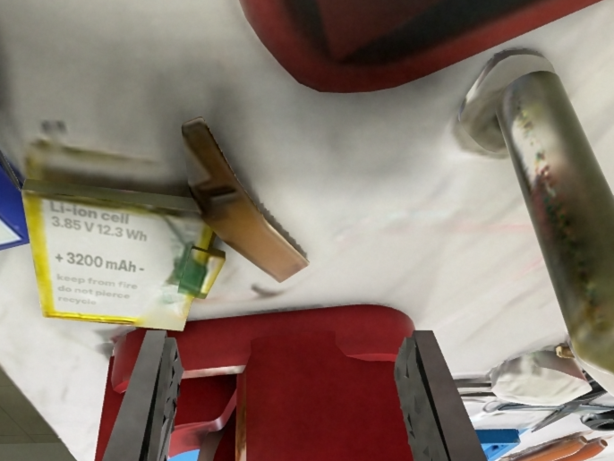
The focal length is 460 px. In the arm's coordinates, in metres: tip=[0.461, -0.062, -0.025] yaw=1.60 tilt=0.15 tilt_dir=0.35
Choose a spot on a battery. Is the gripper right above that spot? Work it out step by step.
Battery: at (89, 235)
Spot straight below the gripper: (273, 164)
Error right in the picture: about -0.066 m
Error up in the picture: about -0.021 m
Picture right, in the arm's axes = (cos(yaw), sin(yaw)) = (cos(1.60), sin(1.60)) = (-0.029, 1.000)
Picture up, in the arm's axes = (-sin(yaw), cos(yaw)) = (-1.000, -0.029)
Move = error right * picture right + error up * picture up = -0.066 * (-0.029, 1.000) + (-0.021) * (-1.000, -0.029) = (0.023, -0.065) m
Goal = tip + move = (0.461, -0.062) + (0.023, -0.065) = (0.484, -0.127) m
Distance to move = sqrt(0.023^2 + (-0.065)^2) = 0.069 m
Lined up (within 0.02 m)? 0.069 >= 0.02, so no
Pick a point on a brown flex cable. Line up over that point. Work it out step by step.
Brown flex cable: at (234, 211)
Spot straight below the gripper: (273, 164)
Error right in the picture: about -0.014 m
Error up in the picture: about -0.012 m
Picture right, in the arm's axes = (cos(yaw), sin(yaw)) = (cos(1.60), sin(1.60)) = (-0.029, 1.000)
Picture up, in the arm's axes = (-sin(yaw), cos(yaw)) = (-1.000, -0.029)
Move = error right * picture right + error up * picture up = -0.014 * (-0.029, 1.000) + (-0.012) * (-1.000, -0.029) = (0.012, -0.014) m
Goal = tip + move = (0.461, -0.062) + (0.012, -0.014) = (0.473, -0.076) m
Distance to move = sqrt(0.012^2 + (-0.014)^2) = 0.018 m
Already lined up (within 0.02 m)? 0.018 < 0.02, so yes
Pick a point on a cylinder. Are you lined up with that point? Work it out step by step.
Cylinder: at (503, 104)
Spot straight below the gripper: (273, 164)
Error right in the picture: about 0.066 m
Error up in the picture: about 0.025 m
Picture right, in the arm's axes = (cos(yaw), sin(yaw)) = (cos(1.60), sin(1.60)) = (-0.029, 1.000)
Picture up, in the arm's axes = (-sin(yaw), cos(yaw)) = (-1.000, -0.029)
Move = error right * picture right + error up * picture up = 0.066 * (-0.029, 1.000) + 0.025 * (-1.000, -0.029) = (-0.027, 0.065) m
Goal = tip + move = (0.461, -0.062) + (-0.027, 0.065) = (0.434, 0.003) m
Distance to move = sqrt((-0.027)^2 + 0.065^2) = 0.070 m
Lined up (within 0.02 m)? 0.070 >= 0.02, so no
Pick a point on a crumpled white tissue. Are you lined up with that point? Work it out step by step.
Crumpled white tissue: at (555, 383)
Spot straight below the gripper: (273, 164)
Error right in the picture: about 0.162 m
Error up in the picture: about -0.152 m
Picture right, in the arm's axes = (cos(yaw), sin(yaw)) = (cos(1.60), sin(1.60)) = (-0.029, 1.000)
Picture up, in the arm's axes = (-sin(yaw), cos(yaw)) = (-1.000, -0.029)
Move = error right * picture right + error up * picture up = 0.162 * (-0.029, 1.000) + (-0.152) * (-1.000, -0.029) = (0.147, 0.166) m
Goal = tip + move = (0.461, -0.062) + (0.147, 0.166) = (0.608, 0.104) m
Distance to move = sqrt(0.147^2 + 0.166^2) = 0.222 m
Lined up (within 0.02 m)? 0.222 >= 0.02, so no
